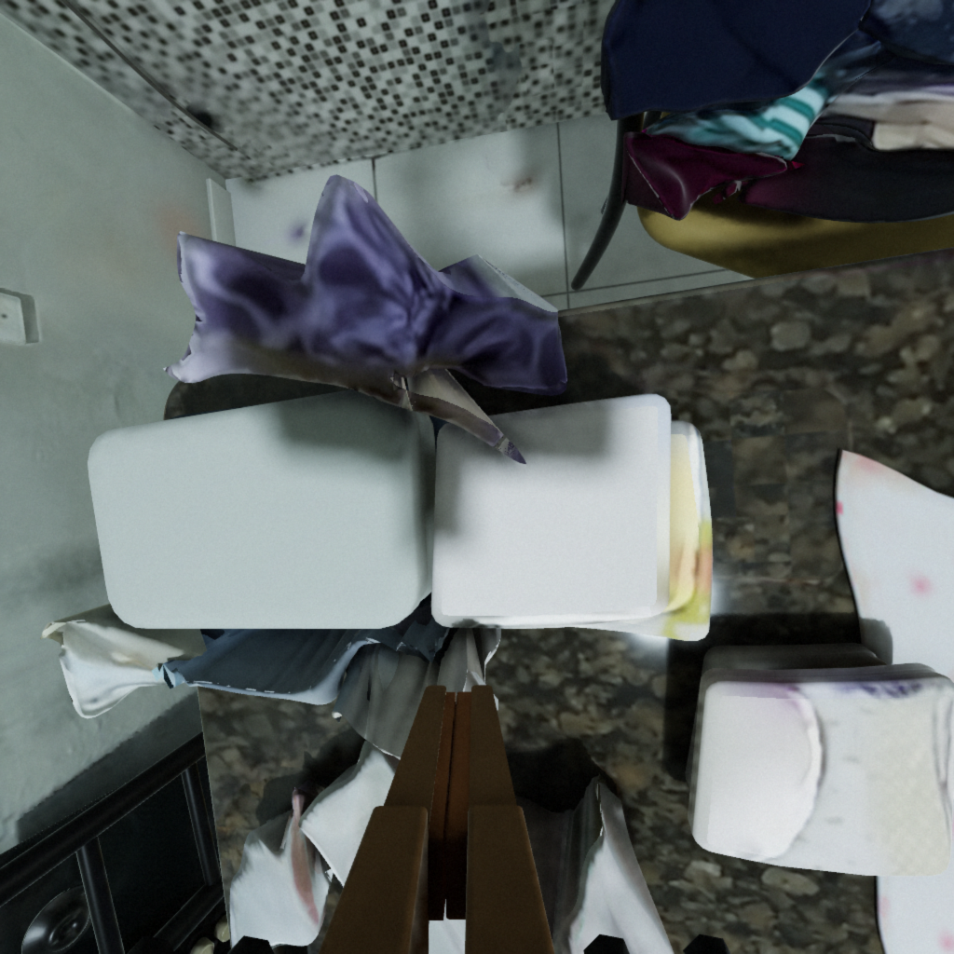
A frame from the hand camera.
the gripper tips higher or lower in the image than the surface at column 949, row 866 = higher
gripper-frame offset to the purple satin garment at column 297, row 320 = left: 6.1cm / up: 10.2cm / forward: 7.2cm
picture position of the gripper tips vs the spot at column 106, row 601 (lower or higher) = lower
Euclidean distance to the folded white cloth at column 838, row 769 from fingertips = 22.3cm
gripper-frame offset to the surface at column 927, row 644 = right: 24.2cm / down: 4.7cm / forward: 13.6cm
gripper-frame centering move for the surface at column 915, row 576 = right: 23.5cm / down: 1.1cm
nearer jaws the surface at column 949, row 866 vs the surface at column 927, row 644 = the surface at column 927, row 644
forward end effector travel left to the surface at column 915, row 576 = 13.7cm
